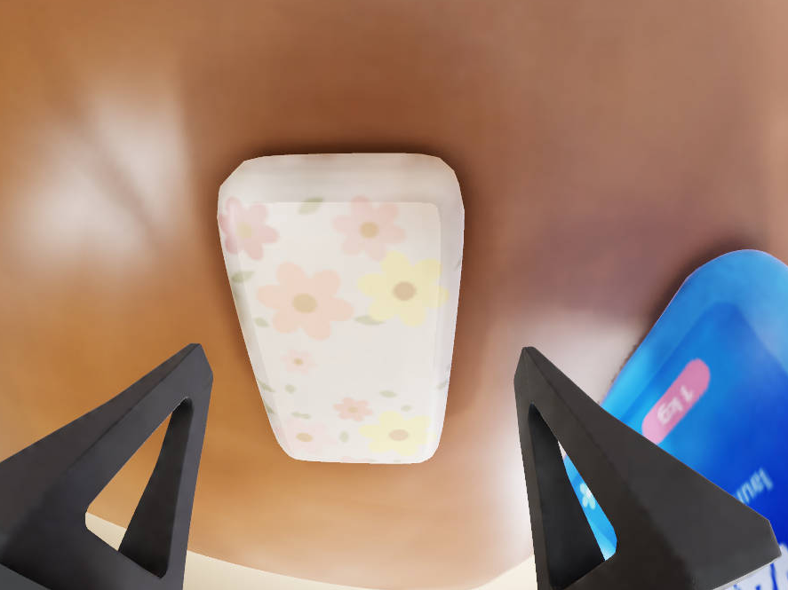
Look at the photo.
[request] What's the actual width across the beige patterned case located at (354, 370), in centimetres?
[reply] 5.6
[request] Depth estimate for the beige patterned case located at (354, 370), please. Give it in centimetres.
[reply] 11.4
